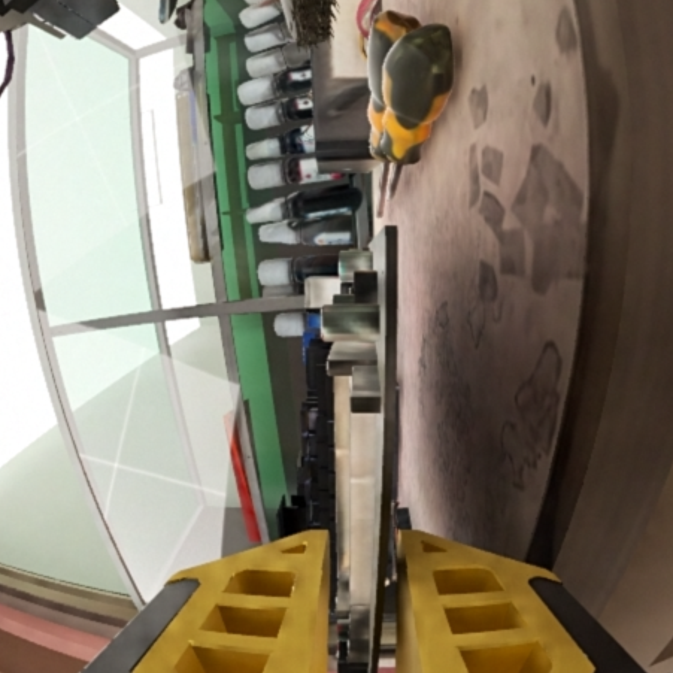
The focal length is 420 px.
[request] How far is the yellow handled screwdriver @ [418, 93] from where the picture was taken (cm)?
[reply] ~14.0 cm
[request] How far above or below the gripper's pointing line does the yellow handled screwdriver @ [418, 93] sit in the in-hand camera (cm)?
[reply] up by 12.0 cm
[request] For the next grasp on the yellow handled screwdriver @ [418, 93], shift left or shift right?
[reply] right
